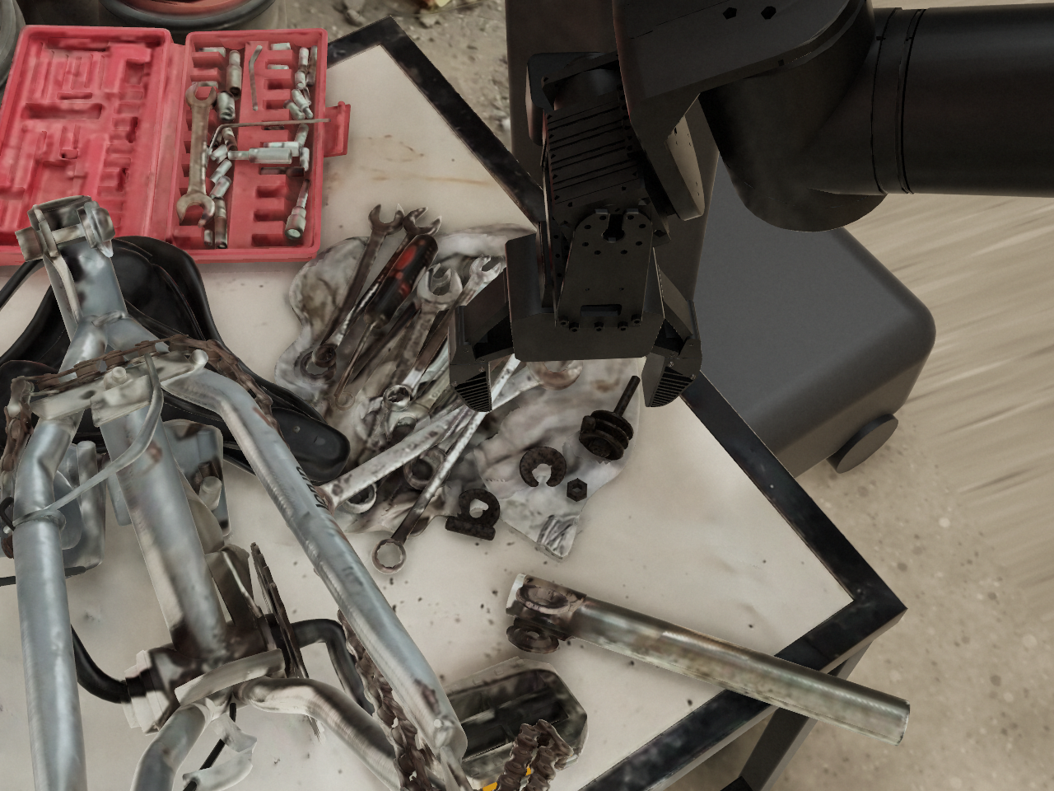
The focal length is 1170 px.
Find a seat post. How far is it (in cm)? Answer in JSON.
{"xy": [541, 616], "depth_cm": 72.6}
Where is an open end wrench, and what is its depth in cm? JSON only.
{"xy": [424, 321], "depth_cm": 85.9}
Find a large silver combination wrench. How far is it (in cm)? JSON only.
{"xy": [448, 427], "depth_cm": 80.4}
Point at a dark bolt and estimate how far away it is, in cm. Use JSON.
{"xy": [608, 443], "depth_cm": 78.7}
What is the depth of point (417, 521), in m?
0.780
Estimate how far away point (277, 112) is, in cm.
95.9
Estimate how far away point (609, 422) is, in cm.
78.4
